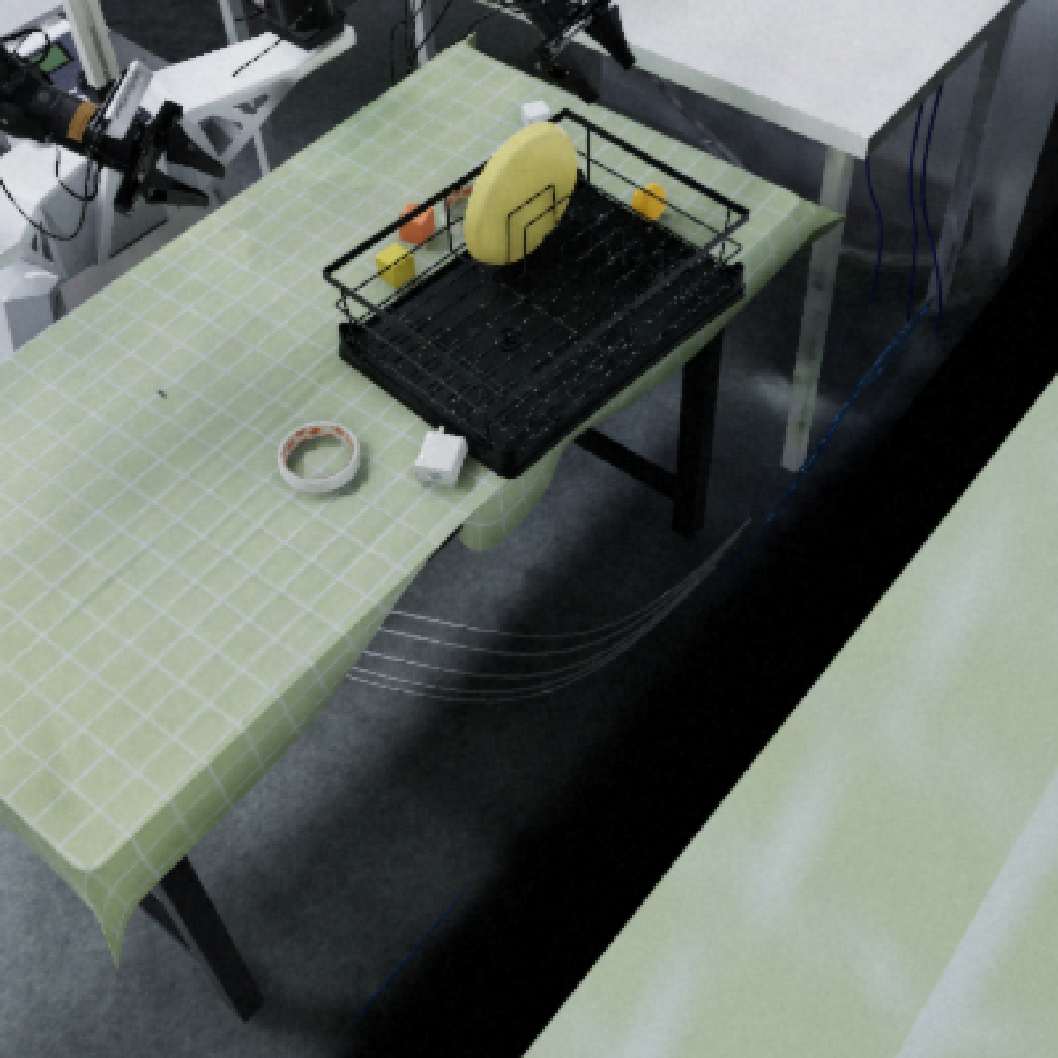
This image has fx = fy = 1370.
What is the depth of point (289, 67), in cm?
188.6
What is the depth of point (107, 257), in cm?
199.9
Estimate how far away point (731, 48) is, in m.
1.868
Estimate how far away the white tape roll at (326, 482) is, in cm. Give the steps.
Actual size ~ 9.3 cm
Edge pixels: (277, 456), (359, 456)
Size in pixels = 359 - 277 = 82 px
Depth = focal length * actual size / size in pixels = 1370 * 9.3 / 82 = 155.4 cm
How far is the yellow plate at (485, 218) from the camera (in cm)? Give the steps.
Actual size ~ 17.8 cm
Edge pixels: (486, 263), (555, 124)
Size in pixels = sqrt((555 - 486)**2 + (263 - 124)**2) = 155 px
Depth = focal length * actual size / size in pixels = 1370 * 17.8 / 155 = 157.3 cm
